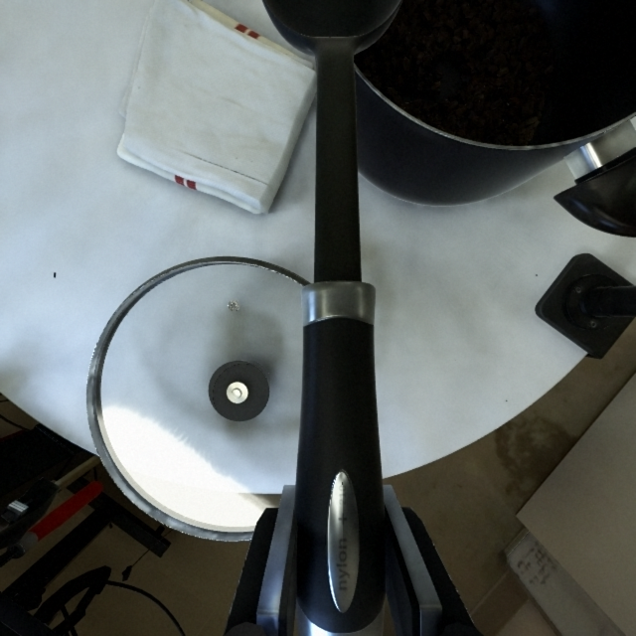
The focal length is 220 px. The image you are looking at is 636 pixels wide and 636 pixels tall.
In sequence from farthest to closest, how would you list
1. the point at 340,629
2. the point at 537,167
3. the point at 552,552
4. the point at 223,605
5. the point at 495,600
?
the point at 223,605 > the point at 495,600 > the point at 552,552 > the point at 537,167 > the point at 340,629

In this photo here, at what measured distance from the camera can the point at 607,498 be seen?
0.80 m

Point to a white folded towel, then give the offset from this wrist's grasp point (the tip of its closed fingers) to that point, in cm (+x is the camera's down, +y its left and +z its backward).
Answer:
[203, 127], offset (-25.4, 11.7, -12.9)

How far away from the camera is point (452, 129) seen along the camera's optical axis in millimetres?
219

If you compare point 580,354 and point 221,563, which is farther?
point 221,563

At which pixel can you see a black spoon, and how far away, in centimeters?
[352, 548], 6.0 centimeters

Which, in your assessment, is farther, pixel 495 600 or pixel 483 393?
pixel 495 600

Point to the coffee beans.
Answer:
(527, 44)

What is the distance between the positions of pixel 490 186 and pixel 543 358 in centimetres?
19.2

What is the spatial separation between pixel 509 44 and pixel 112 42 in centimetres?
40.0

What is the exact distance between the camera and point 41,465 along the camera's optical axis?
12.64 inches

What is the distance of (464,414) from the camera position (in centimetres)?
24.2

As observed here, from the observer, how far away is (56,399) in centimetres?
25.3

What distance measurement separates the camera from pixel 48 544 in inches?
41.58

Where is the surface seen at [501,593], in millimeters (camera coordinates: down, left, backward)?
(1203, -800, -973)

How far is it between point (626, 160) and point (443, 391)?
0.688 ft

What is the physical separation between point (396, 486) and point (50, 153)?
135.7 cm

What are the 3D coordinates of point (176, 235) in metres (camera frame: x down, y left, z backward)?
(-0.090, 0.153, -0.242)

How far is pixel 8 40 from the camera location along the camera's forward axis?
23.7 centimetres

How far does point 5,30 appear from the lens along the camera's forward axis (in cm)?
23.7
